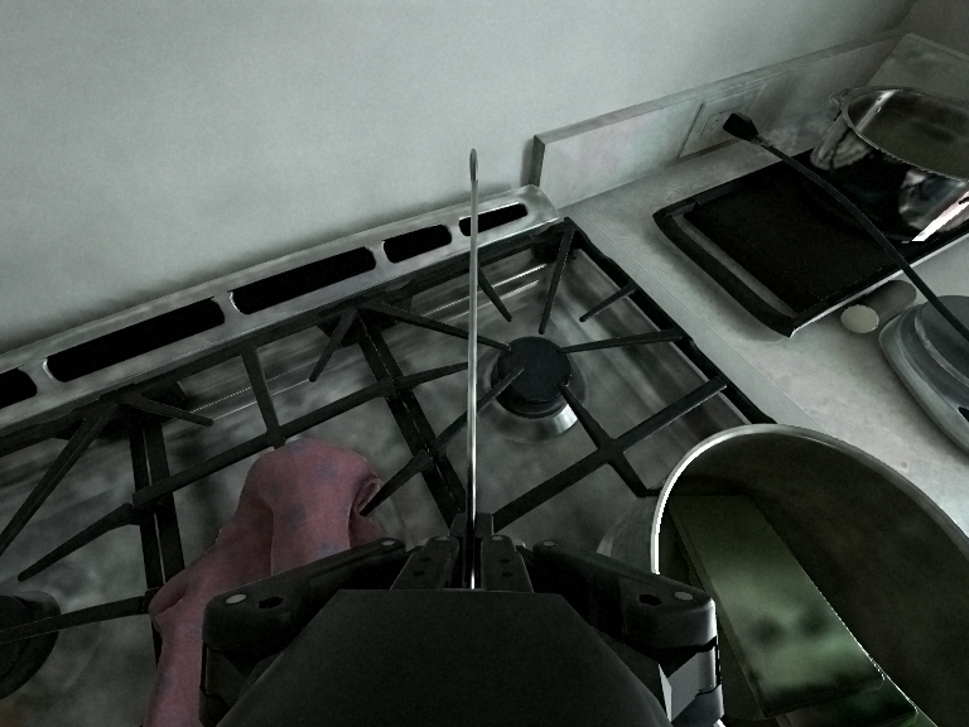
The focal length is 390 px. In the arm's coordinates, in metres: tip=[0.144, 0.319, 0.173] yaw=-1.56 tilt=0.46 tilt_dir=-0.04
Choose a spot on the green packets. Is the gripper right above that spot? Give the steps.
Green packets: pixel (751, 608)
Where the gripper would land: (475, 560)
Gap right in the picture ≈ 0.154 m
Gap up in the picture ≈ -0.031 m
Picture right, in the arm's axes = (cos(yaw), sin(yaw)) = (cos(-1.56), sin(-1.56)) = (0.011, -1.000)
Picture up, in the arm's axes = (-sin(yaw), cos(yaw)) = (1.000, 0.011)
Move = gap right · picture right + gap up · picture up = 0.154 · (0.011, -1.000) + (-0.031) · (1.000, 0.011) = (-0.029, -0.154) m
New position = tip + move = (0.144, 0.319) + (-0.029, -0.154) = (0.115, 0.165) m
Length of the move = √((-0.029)² + (-0.154)²) = 0.157 m
Lined up (within 0.02 m)? 0.157 ≥ 0.02, so no
